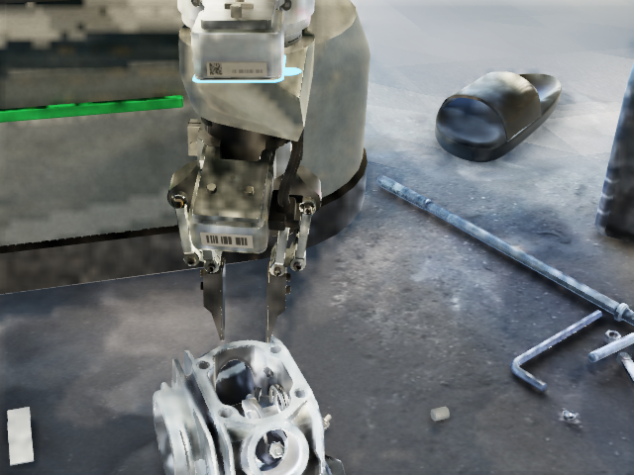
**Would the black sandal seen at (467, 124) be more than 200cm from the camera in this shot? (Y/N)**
N.

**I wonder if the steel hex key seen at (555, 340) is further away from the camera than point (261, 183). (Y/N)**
Y.

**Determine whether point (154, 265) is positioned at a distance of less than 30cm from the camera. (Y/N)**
N.

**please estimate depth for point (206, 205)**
47.8cm.

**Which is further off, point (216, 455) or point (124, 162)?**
Point (124, 162).

